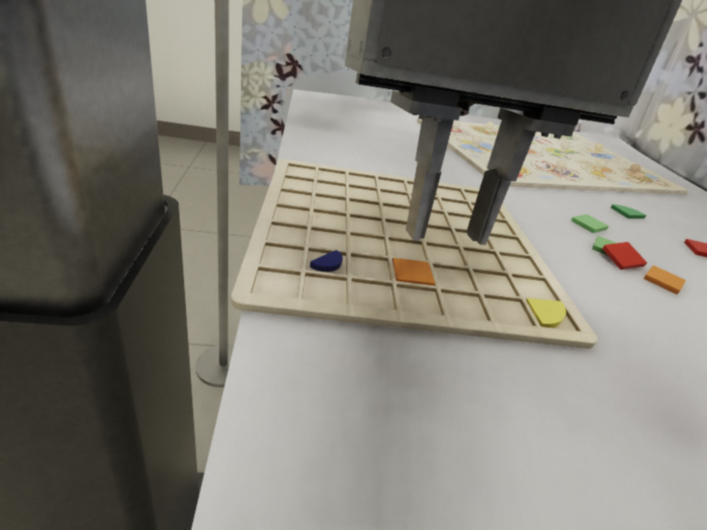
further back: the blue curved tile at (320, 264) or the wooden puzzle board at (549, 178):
The wooden puzzle board
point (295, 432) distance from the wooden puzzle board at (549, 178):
45 centimetres
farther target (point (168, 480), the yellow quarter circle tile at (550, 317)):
Point (168, 480)
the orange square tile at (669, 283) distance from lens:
34 centimetres
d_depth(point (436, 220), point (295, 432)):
19 centimetres
